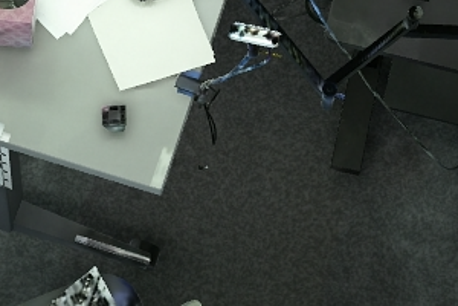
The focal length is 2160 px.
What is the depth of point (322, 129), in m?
5.143
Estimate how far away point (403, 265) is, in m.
5.015
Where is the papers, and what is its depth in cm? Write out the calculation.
Pixel: (144, 34)
Endpoints: (103, 51), (196, 13)
Span in pixels = √((196 - 103)² + (51 - 13)²) = 100 px
Physical span ≈ 20.9 cm
Distance = focal length × physical span / span in pixels = 2160 × 20.9 / 100 = 451.4 cm
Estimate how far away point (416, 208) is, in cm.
507.1
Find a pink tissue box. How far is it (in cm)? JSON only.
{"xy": [16, 14], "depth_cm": 427.8}
